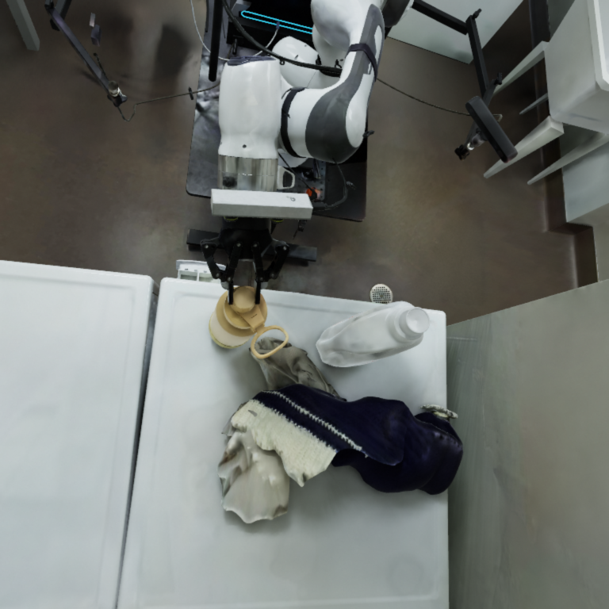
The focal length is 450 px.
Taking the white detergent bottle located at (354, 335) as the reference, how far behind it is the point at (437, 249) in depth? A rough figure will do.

approx. 66 inches

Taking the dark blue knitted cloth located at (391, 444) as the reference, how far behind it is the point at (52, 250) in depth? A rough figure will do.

approx. 43 inches

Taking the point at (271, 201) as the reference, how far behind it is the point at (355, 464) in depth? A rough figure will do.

approx. 14 inches

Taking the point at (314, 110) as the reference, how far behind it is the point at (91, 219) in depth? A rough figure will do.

approx. 56 inches

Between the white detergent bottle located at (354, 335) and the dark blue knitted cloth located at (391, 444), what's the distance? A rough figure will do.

approx. 10 inches

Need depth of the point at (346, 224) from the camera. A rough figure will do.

approx. 94 inches

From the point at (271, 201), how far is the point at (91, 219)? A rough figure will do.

approx. 69 inches

